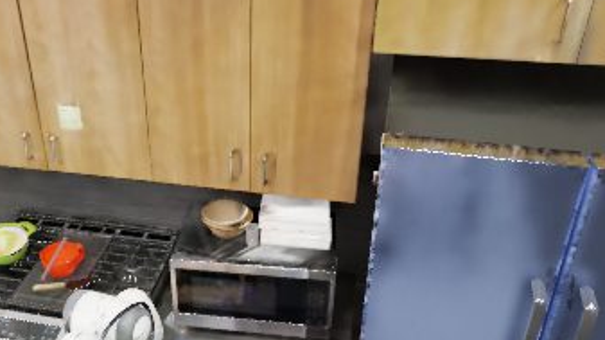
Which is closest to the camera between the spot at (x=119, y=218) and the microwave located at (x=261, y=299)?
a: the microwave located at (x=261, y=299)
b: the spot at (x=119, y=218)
a

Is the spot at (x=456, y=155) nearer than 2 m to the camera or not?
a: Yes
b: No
a

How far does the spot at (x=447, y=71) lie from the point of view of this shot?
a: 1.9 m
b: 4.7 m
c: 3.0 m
a

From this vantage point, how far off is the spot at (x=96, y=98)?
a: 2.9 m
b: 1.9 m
b

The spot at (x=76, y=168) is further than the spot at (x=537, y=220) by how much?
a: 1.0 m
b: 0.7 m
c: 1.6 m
b

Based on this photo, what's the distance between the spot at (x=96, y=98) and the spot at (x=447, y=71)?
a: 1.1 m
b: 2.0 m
a

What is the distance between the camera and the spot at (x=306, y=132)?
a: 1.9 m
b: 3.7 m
a

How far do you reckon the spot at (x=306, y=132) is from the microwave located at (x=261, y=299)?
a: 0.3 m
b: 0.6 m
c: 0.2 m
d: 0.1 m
b

